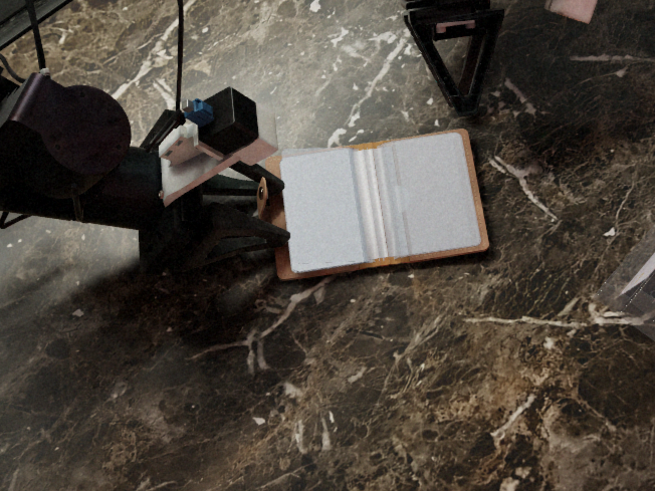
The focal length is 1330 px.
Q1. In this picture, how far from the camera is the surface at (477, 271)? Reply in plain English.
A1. About 958 millimeters from the camera.

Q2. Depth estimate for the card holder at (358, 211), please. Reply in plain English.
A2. About 978 millimeters from the camera.

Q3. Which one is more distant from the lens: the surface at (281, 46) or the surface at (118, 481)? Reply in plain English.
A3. That's the surface at (281, 46).

